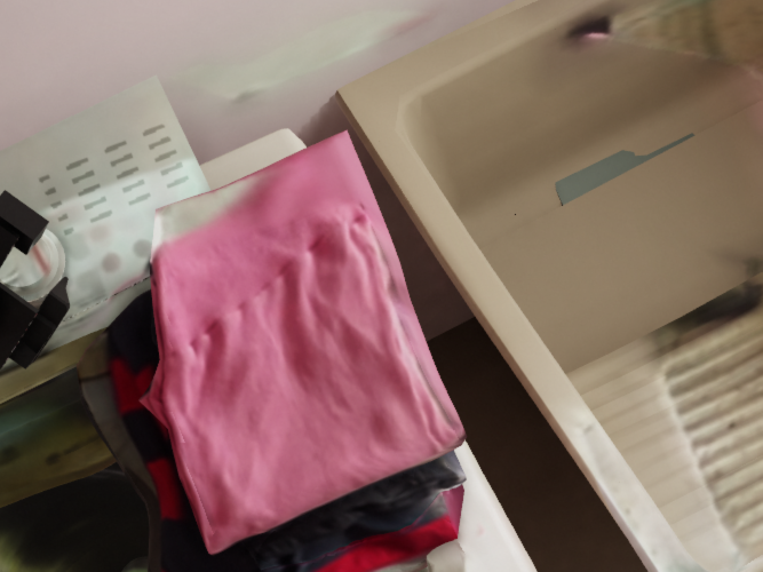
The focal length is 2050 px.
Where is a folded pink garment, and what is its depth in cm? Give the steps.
Position in the image: (271, 288)
Endpoints: (211, 190), (339, 498)
Span in the image = sqrt((339 - 211)^2 + (498 - 190)^2) = 334 px
Real span: about 27.5 cm
Distance from the camera = focal length * real span / span in the image = 2050 * 27.5 / 334 = 168.8 cm
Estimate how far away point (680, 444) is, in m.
1.935
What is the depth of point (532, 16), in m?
1.995
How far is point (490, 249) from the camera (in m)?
2.197
